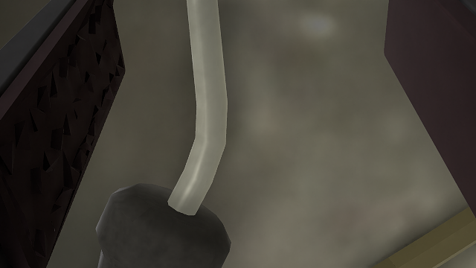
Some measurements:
[request] Sideways distance, fingertips to the surface at x=211, y=44 in inches? Tell me briefly.
[reply] Just about 0.4 in to the left.
[request] Sideways distance, fingertips to the surface at x=219, y=223 in inches? Tell me briefly.
[reply] Just about 0.3 in to the left.
[request] Sideways distance, fingertips to the surface at x=195, y=212 in inches? Tell me briefly.
[reply] Just about 0.6 in to the left.
[request] How far ahead, along the approach direction, is the surface at x=195, y=212 from the gripper fingers in inches? Tell me briefly.
[reply] Still 0.2 in.
[request] how far in front of the tool tip is the surface at x=211, y=44, along the approach
I need it in inches. Tell me briefly.
[reply] Approximately 1.0 in.
